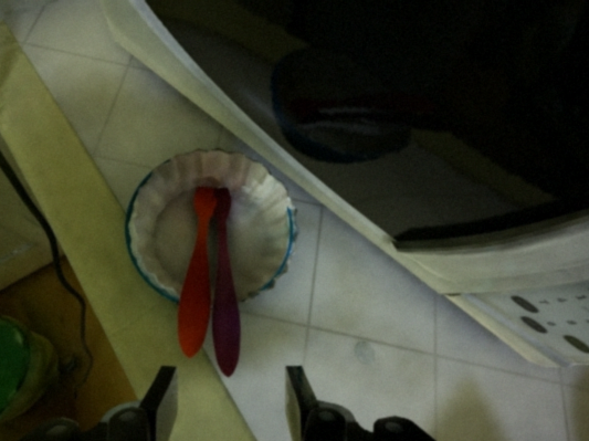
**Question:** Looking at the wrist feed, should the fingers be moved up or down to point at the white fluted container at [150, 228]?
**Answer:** up

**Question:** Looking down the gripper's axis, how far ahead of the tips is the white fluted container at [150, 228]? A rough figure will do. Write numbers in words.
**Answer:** eleven centimetres

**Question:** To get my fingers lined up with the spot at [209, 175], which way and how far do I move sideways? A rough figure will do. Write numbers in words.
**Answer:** left: two centimetres

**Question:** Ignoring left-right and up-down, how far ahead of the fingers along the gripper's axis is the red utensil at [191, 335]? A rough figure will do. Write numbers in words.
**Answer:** five centimetres

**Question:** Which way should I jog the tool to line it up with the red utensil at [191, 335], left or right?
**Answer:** left

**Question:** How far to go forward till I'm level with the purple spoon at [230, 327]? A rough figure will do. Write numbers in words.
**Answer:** six centimetres

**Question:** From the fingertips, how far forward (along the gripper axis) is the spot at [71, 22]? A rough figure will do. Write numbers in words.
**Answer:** twenty-one centimetres

